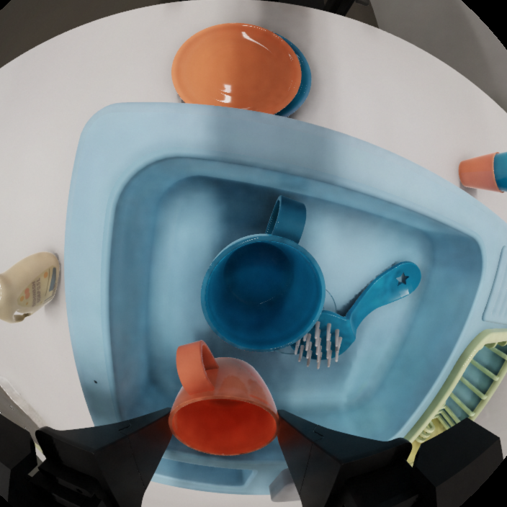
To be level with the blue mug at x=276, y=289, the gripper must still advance 29 mm.
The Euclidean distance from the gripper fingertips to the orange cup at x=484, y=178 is 297 mm.
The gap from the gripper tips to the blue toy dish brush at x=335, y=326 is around 84 mm.
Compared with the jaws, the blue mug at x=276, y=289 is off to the right.
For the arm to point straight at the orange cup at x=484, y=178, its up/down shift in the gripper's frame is 165 mm up.
